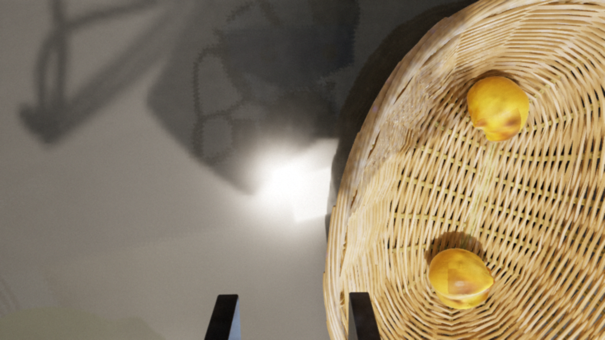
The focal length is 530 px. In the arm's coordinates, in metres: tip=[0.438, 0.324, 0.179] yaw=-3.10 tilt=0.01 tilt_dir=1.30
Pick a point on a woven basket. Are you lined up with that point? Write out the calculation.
Woven basket: pixel (545, 26)
Going straight down, the gripper lands at: (299, 202)
Offset right in the image ≈ 0.112 m
Offset up in the image ≈ 0.095 m
Image right, in the arm's axes = (cos(yaw), sin(yaw)) = (cos(-3.10), sin(-3.10)) = (-0.999, -0.042)
Image up, in the arm's axes = (-sin(yaw), cos(yaw)) = (0.042, -0.999)
Move = offset right · image right + offset up · image up = 0.112 · (-0.999, -0.042) + 0.095 · (0.042, -0.999) = (-0.108, -0.100) m
Target = tip + move = (0.438, 0.324) + (-0.108, -0.100) = (0.330, 0.224) m
Length of the move = √((-0.108)² + (-0.100)²) = 0.147 m
Lined up (within 0.02 m)? 0.147 ≥ 0.02, so no
